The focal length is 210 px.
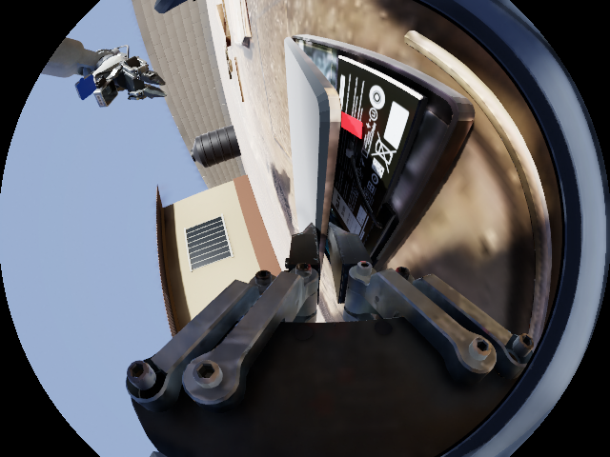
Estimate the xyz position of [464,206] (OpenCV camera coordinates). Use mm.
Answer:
(93, -13, 98)

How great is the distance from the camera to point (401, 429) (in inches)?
0.86

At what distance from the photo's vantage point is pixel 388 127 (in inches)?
4.47

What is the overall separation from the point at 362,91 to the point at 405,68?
0.040 metres

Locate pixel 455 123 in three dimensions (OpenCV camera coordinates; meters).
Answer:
(0.066, -0.046, 0.068)

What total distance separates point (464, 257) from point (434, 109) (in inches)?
3.59

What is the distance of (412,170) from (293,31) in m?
0.250

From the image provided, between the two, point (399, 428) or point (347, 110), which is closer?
point (399, 428)

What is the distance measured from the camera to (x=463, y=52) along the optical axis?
55 millimetres

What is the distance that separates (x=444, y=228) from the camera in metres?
0.119

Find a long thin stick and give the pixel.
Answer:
(483, 94)

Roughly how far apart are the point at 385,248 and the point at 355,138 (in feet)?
0.304

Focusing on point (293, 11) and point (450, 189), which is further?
point (293, 11)

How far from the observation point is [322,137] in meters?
0.068

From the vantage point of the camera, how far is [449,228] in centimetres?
11.5

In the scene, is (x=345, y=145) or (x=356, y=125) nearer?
(x=356, y=125)

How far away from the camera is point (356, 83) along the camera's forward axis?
12.1cm

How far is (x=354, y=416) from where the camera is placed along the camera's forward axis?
0.085 ft
